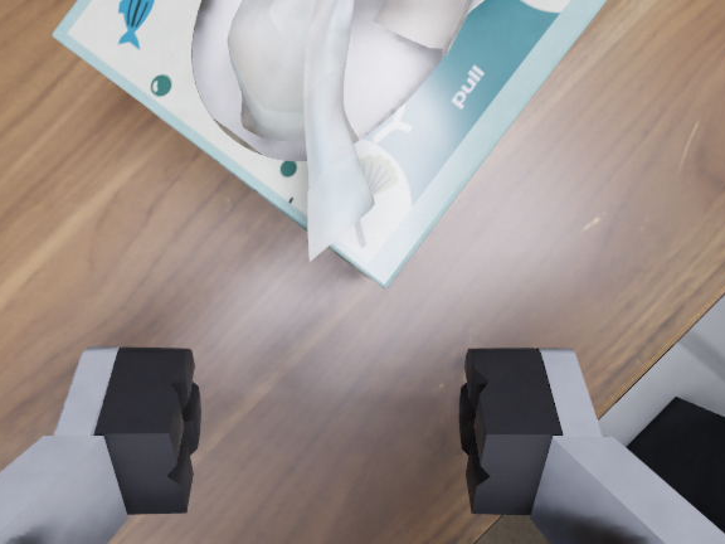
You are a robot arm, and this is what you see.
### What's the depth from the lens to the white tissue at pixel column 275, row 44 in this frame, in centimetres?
17.1cm

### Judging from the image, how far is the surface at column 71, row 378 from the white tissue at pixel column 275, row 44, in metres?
0.217m

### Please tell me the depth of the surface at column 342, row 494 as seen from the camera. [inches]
13.4in

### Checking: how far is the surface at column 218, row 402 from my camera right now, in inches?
13.3in

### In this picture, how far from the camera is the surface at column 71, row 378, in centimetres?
33.5cm

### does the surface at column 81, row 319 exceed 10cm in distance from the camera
yes

